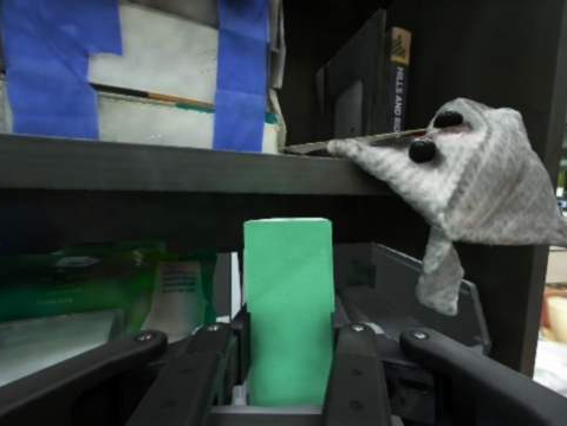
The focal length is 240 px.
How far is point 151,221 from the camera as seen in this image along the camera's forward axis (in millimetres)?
477

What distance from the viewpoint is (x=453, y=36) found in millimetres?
306

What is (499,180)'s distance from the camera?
0.458 feet

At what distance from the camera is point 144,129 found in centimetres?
21.8

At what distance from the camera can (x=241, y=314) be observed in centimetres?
10.0

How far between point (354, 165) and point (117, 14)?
0.732 ft

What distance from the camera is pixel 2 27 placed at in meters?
0.189

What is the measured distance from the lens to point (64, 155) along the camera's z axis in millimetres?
132

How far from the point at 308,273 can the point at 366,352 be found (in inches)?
1.56

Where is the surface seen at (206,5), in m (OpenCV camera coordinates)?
(-0.072, -0.201, 0.241)

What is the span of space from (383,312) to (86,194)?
0.520 meters

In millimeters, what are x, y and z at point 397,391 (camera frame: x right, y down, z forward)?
(34, 51, 65)

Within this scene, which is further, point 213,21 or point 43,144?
point 213,21

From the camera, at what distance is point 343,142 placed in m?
0.168

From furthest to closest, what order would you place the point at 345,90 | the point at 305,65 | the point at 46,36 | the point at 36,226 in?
the point at 305,65
the point at 36,226
the point at 345,90
the point at 46,36

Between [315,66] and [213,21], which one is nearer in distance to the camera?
[213,21]

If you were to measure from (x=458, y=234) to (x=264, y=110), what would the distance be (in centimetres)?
20.6
